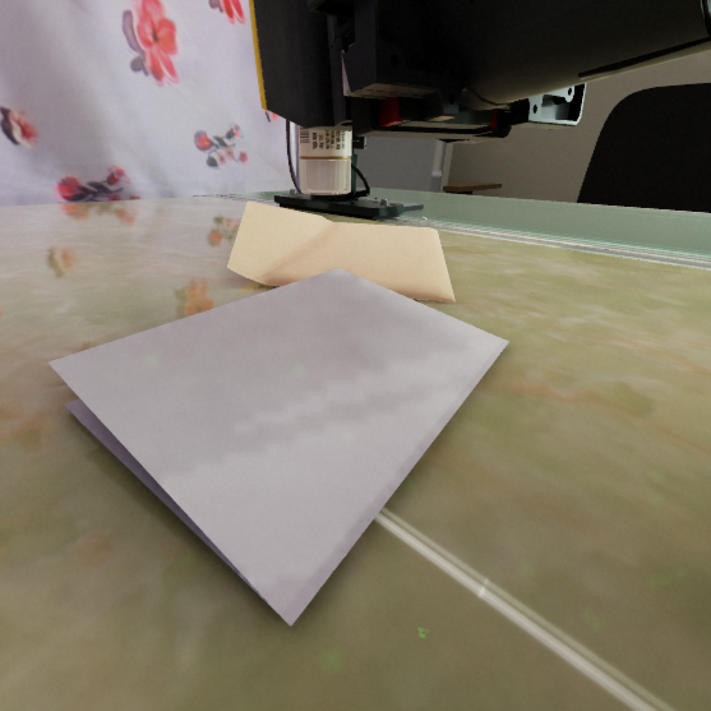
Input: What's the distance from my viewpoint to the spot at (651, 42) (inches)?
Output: 2.8 in
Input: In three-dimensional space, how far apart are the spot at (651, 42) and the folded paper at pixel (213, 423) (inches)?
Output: 4.6 in
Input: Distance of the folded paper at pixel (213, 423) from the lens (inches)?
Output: 3.2 in
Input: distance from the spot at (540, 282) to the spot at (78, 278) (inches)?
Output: 10.7 in
